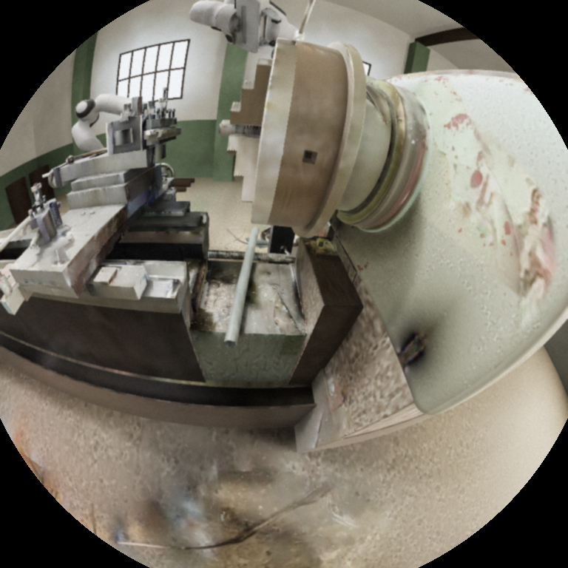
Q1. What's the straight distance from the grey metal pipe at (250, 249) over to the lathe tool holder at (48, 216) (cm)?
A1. 60.7 cm

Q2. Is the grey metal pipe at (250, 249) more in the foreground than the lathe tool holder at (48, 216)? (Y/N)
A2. N

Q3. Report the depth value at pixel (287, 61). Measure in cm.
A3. 15.9 cm

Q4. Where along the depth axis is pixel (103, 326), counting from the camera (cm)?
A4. 42.9 cm

